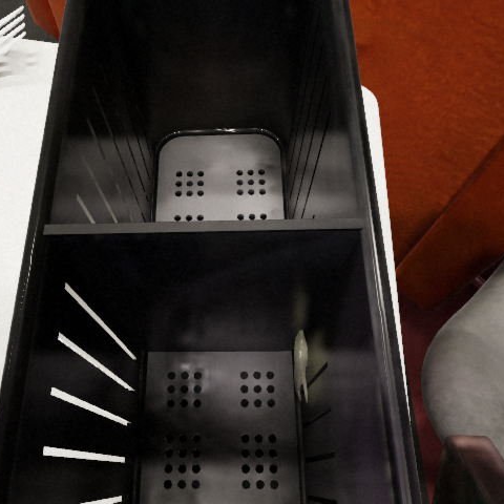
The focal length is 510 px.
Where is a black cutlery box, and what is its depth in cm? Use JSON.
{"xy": [98, 228], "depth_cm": 9.0}
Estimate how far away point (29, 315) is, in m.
0.08
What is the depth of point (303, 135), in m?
0.15
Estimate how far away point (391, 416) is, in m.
0.07
